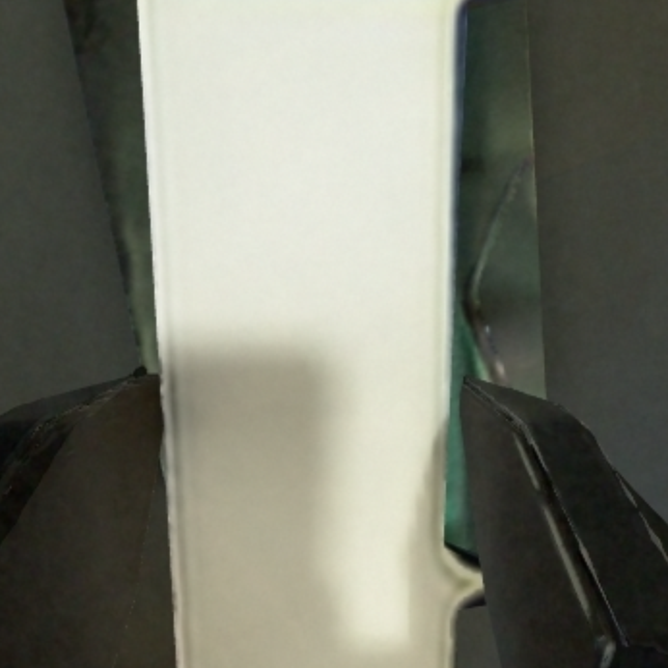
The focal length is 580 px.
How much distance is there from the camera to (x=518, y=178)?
13.8 centimetres

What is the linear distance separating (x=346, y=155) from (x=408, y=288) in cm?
2.1

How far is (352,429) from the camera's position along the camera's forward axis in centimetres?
9.0

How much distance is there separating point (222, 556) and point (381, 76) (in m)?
0.08

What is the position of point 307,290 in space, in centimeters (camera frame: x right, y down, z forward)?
(-0.4, -0.7, 8.7)

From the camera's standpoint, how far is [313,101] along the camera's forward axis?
0.08 m

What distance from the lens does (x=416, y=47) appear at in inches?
3.22

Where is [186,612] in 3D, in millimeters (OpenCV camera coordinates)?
(-24, 46, 95)

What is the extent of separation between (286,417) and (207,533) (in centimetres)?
2.3

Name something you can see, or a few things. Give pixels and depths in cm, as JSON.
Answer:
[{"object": "white strip", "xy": [298, 317], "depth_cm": 8.8}]

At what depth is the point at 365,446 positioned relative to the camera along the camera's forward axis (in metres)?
0.09

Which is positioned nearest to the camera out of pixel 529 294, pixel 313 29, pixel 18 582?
pixel 18 582

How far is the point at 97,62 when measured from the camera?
0.448 ft

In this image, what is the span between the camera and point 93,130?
138 millimetres

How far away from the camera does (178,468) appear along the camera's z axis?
9.2 centimetres

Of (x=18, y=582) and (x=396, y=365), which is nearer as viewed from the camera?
(x=18, y=582)

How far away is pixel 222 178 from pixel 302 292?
0.02 metres

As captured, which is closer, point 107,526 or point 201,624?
point 107,526
